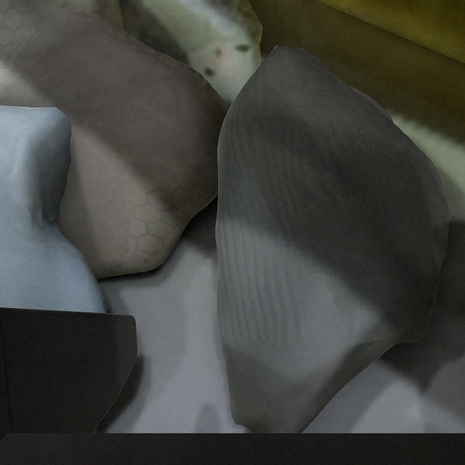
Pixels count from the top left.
As shown by the wrist cam, the gripper reaches point (251, 401) in aim by moving down.
The fingertips will meet point (2, 151) after a gripper-frame move of eight centimetres to the left, four centimetres up and two centimetres forward.
Measured in the wrist cam image, point (163, 99)'s vertical distance from the end effector's aim line is five centimetres up.
Projected onto the approach axis, the distance from the fingertips to point (251, 401) comes to one centimetre.
Ignoring sideways offset, point (163, 99) is ahead of the fingertips along the gripper's pointing direction by six centimetres.
The arm's lateral step to align the jaws with point (163, 99) is five centimetres to the left.
Seen from the wrist camera, point (251, 401) is offset from the fingertips by two centimetres to the left.
